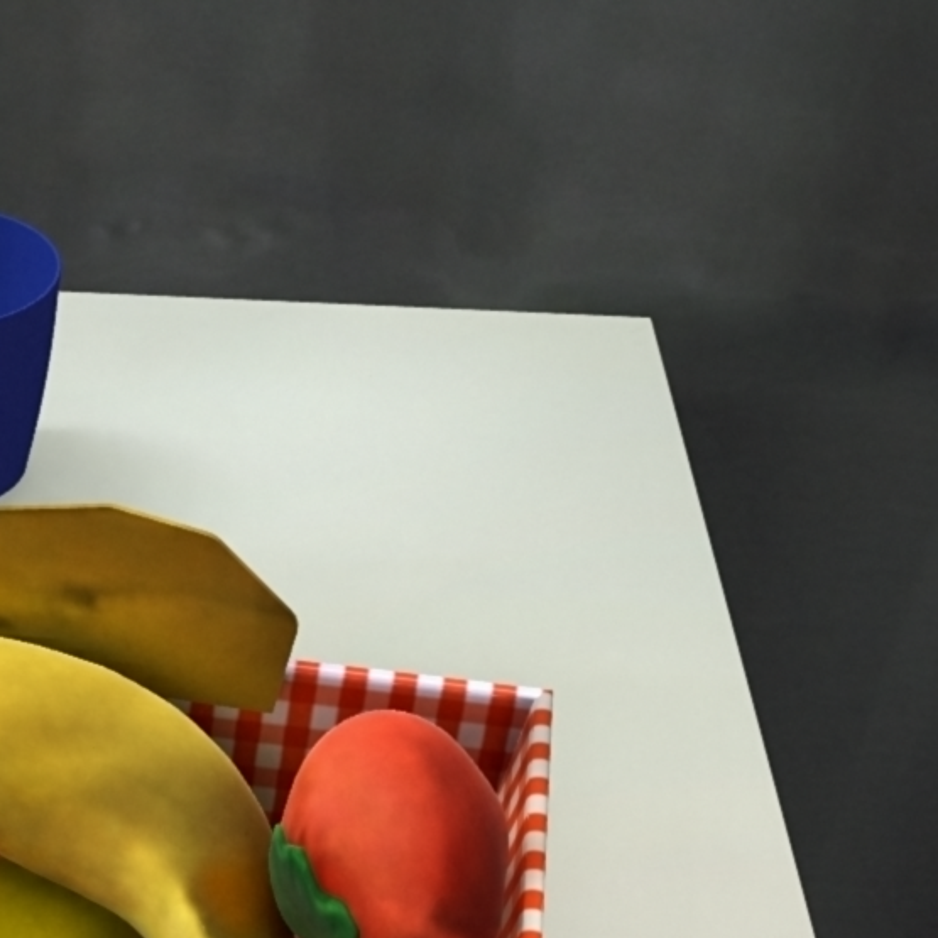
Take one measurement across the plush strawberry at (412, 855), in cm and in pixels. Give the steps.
Real span ~ 4.8 cm
Edges: (285, 805), (503, 892)
Span in the image = sqrt((503 - 285)**2 + (892 - 805)**2) = 235 px
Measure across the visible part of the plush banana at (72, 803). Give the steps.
Real span ~ 4.8 cm
Edges: (21, 865), (160, 698)
Span in the image = sqrt((160 - 21)**2 + (865 - 698)**2) = 217 px
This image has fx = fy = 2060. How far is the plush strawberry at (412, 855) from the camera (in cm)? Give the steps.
Distance = focal length * real span / span in the image = 2060 * 4.8 / 235 = 42.1 cm
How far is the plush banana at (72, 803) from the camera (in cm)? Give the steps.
Distance = focal length * real span / span in the image = 2060 * 4.8 / 217 = 45.6 cm
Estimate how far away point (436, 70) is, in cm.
107.1
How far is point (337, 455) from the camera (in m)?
0.729
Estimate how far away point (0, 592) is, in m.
0.476
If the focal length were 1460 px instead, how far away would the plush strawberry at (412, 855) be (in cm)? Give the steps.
Distance = focal length * real span / span in the image = 1460 * 4.8 / 235 = 29.8 cm
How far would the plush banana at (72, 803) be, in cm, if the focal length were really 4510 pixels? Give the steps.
Distance = focal length * real span / span in the image = 4510 * 4.8 / 217 = 99.8 cm
